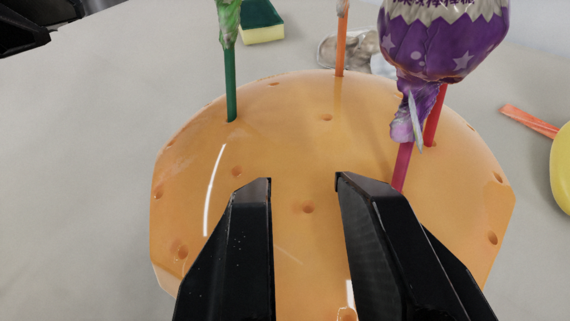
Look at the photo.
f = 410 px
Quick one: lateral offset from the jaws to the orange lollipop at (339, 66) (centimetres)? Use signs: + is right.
2.2
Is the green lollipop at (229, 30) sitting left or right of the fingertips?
left
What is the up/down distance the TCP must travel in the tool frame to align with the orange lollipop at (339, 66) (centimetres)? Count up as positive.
0.4
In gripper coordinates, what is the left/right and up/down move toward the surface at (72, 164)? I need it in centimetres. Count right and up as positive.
-24.0, -18.8
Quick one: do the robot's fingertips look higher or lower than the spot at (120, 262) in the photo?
Higher.
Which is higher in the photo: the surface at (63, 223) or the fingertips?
The fingertips.
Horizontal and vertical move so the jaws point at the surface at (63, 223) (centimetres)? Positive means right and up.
-22.0, -20.7
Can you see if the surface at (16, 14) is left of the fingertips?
Yes.
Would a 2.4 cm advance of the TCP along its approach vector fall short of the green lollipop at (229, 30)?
Yes.
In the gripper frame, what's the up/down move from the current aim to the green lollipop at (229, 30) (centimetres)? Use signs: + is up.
2.7
